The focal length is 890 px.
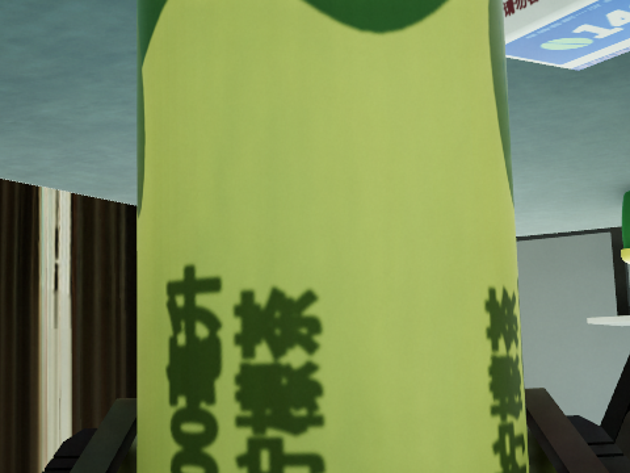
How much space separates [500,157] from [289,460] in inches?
2.07

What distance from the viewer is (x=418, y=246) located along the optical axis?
11.5cm

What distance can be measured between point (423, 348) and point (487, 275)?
0.016 metres

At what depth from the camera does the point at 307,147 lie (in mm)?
115

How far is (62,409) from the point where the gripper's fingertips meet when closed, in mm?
1359

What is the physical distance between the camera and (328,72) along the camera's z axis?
0.116 metres

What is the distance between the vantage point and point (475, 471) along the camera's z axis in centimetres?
11.5

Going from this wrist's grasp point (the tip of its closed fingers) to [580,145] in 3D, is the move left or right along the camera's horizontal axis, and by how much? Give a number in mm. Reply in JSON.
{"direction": "right", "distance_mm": 190}

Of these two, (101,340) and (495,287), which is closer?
(495,287)

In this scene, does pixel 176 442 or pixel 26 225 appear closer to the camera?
pixel 176 442

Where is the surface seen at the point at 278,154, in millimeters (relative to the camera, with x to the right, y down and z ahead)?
(-5, -11, 115)

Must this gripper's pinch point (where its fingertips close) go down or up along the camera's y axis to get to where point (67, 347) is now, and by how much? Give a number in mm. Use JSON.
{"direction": "down", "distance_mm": 143}

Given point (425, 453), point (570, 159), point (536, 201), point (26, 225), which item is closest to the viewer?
point (425, 453)

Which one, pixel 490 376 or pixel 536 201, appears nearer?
pixel 490 376

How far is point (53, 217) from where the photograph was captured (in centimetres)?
145.9

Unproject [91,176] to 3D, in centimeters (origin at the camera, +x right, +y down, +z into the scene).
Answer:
(-17.4, -4.7, 69.6)

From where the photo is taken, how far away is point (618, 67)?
0.474 m

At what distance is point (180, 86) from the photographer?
0.123 metres

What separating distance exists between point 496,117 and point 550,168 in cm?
62.1

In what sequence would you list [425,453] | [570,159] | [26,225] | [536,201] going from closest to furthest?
[425,453], [570,159], [536,201], [26,225]

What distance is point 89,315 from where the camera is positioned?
4.812 feet

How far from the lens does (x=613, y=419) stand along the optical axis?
24.9cm

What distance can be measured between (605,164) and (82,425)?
39.82 inches

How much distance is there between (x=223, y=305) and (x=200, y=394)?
0.040ft

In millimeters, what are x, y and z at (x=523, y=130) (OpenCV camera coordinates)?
(140, -71, 600)

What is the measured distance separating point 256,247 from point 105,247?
4.647 ft

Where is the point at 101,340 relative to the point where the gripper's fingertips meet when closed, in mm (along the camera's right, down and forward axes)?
(-353, 135, 1317)
